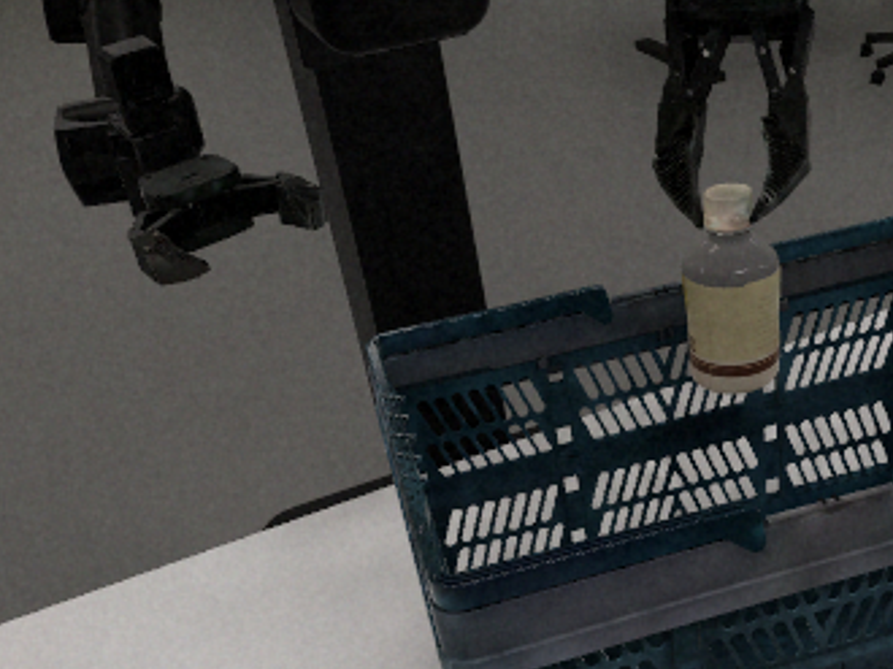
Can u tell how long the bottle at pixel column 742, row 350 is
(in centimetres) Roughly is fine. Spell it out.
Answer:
Eleven centimetres
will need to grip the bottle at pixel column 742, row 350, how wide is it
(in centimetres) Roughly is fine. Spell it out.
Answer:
Six centimetres
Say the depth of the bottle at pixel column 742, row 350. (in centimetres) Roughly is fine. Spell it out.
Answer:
Seventy-six centimetres
